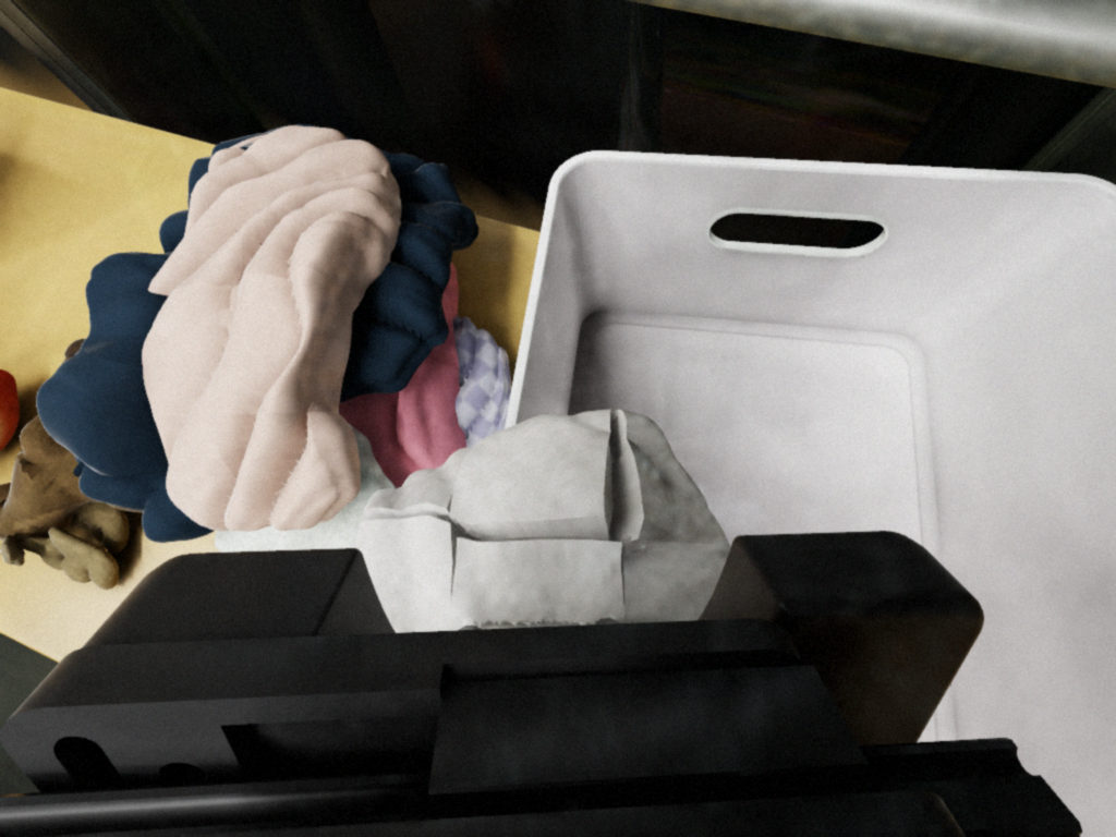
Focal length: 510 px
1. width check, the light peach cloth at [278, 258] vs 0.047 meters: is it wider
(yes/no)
yes
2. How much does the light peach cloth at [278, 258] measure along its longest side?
0.245 meters
